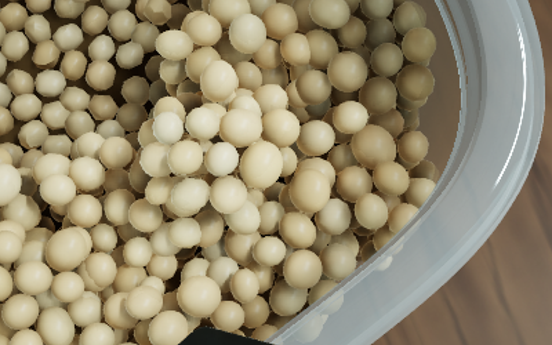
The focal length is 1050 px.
Q: What's the straight distance from the spot at (398,199) over to the spot at (188,269) (millimetres)? Format: JSON
A: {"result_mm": 38}
Q: how far away is the spot at (537,264) from the camera in this shot
Answer in millimetres. Format: JSON
A: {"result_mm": 224}
Q: For this image, is the spot at (188,269) less than 300mm away from the camera? Format: JSON
A: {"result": true}
Q: Quick one: depth of the spot at (398,199) (millimetres)? Format: JSON
A: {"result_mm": 182}
Q: The spot at (13,271) is how far from the camera (millimetres)? Format: JSON
A: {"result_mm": 188}
Q: Tell me how far it is between the spot at (537,264) and the spot at (13,271). Answer in millimetres. Format: JSON
A: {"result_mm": 109}
Q: What distance separates the spot at (353,51) from the camera (millimetres)? Format: JSON
A: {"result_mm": 186}
Q: Looking at this photo, what's the depth of the spot at (192,113) (millimetres)? Format: JSON
A: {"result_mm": 167}
